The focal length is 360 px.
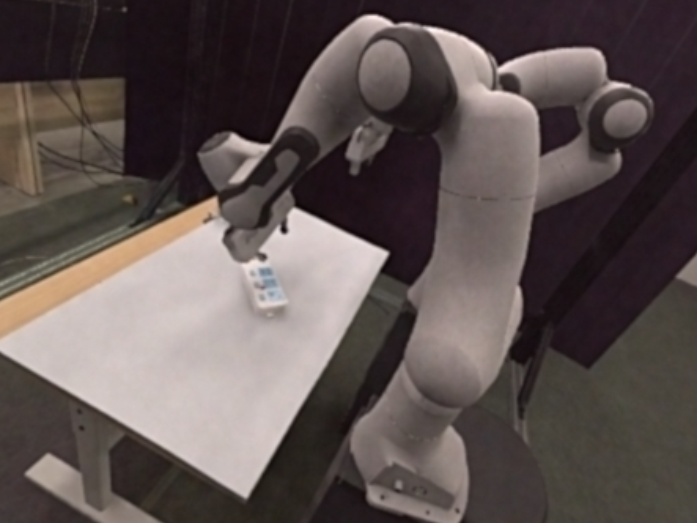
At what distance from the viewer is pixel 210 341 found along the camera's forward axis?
0.791 meters

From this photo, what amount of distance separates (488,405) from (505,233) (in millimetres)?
1544

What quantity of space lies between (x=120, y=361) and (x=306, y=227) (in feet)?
2.105

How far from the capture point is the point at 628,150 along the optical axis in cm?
151.7

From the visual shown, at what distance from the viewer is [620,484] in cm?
155.9

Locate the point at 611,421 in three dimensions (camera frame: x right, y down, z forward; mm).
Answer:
(1338, 798, 1821)

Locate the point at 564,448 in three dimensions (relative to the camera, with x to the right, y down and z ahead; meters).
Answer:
(0.961, 0.813, 1.621)

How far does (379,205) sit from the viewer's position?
1986 millimetres

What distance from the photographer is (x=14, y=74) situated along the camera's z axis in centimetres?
153.2

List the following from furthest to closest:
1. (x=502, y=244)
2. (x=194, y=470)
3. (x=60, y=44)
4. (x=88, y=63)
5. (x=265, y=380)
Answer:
(x=88, y=63) → (x=60, y=44) → (x=265, y=380) → (x=194, y=470) → (x=502, y=244)

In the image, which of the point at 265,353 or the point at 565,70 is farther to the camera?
the point at 265,353

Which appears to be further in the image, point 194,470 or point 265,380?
point 265,380

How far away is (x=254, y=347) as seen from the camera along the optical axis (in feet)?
2.650

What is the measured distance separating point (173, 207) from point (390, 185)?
123.9 cm

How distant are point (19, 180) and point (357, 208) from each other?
1.659 meters

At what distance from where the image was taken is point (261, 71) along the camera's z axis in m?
1.901

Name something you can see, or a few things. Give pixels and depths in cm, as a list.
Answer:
- white power strip [258,278]: 92.7 cm

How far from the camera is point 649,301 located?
1730mm
